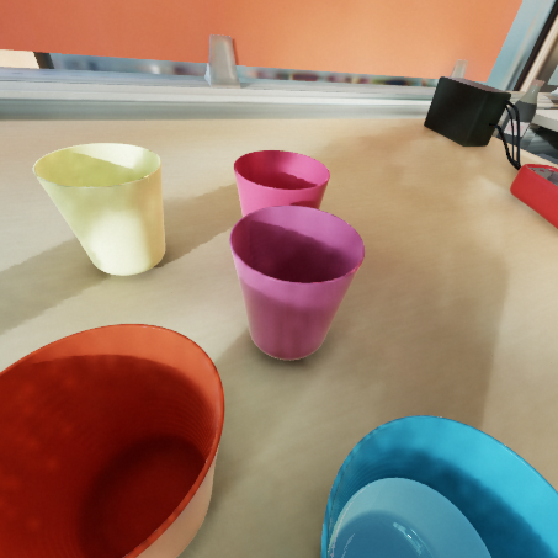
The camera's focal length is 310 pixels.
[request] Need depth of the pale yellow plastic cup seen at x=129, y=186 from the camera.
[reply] 8.4 inches.
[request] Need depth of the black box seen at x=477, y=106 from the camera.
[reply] 22.5 inches.
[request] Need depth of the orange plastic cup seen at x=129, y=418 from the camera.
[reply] 6.2 inches.
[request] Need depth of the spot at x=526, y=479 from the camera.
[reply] 3.7 inches.
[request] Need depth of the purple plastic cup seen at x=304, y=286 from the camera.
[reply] 5.9 inches.
